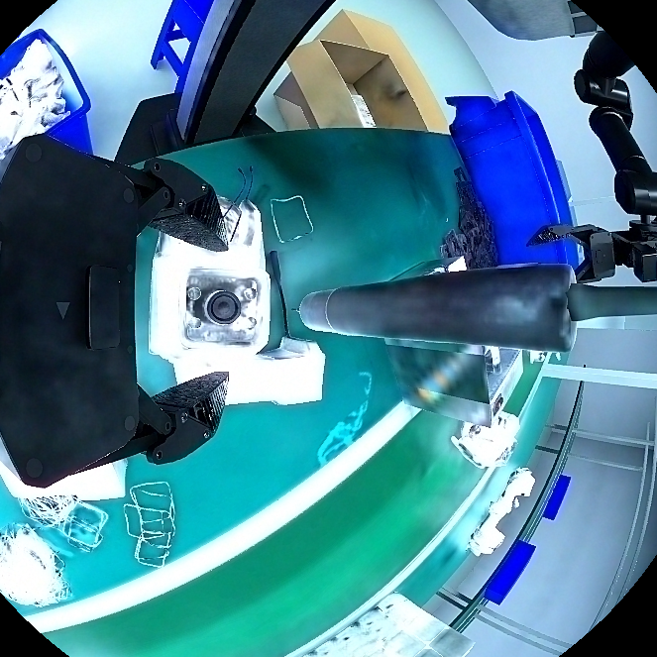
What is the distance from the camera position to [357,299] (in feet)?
0.580

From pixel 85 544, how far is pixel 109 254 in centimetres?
35.5

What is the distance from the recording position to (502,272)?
4.07 inches

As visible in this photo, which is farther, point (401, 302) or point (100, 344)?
point (401, 302)

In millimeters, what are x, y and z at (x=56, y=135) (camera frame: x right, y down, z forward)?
(-754, -545, 394)

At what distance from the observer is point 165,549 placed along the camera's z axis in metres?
0.224

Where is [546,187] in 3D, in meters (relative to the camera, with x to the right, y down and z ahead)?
(0.454, -0.285, 0.416)

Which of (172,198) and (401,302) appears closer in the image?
(172,198)

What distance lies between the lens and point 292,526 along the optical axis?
0.329 meters

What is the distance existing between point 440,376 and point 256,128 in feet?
2.839

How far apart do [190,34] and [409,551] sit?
1627 millimetres

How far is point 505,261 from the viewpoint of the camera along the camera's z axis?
1.938ft

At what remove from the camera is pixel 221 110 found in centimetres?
44.3

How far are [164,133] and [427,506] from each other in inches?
44.32

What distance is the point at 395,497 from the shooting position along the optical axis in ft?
1.469

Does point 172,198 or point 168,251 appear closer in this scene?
point 172,198

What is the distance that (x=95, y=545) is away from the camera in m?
0.174
